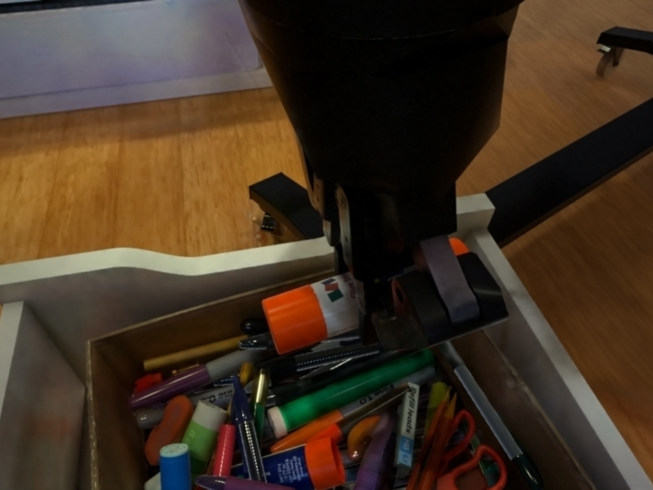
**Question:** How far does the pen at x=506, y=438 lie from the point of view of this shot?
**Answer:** Around 28.4 centimetres.

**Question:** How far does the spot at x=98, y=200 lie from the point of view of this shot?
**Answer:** Around 101.1 centimetres.

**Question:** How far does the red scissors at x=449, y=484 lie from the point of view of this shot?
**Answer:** Around 28.6 centimetres.

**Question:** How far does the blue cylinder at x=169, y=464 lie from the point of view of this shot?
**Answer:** Around 25.5 centimetres.

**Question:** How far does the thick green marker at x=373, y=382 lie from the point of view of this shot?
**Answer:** Around 33.1 centimetres.

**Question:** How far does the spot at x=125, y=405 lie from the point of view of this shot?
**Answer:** Around 32.8 centimetres.

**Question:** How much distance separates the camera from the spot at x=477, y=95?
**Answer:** Around 12.1 centimetres.

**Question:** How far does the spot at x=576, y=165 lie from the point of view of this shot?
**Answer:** Around 88.6 centimetres.

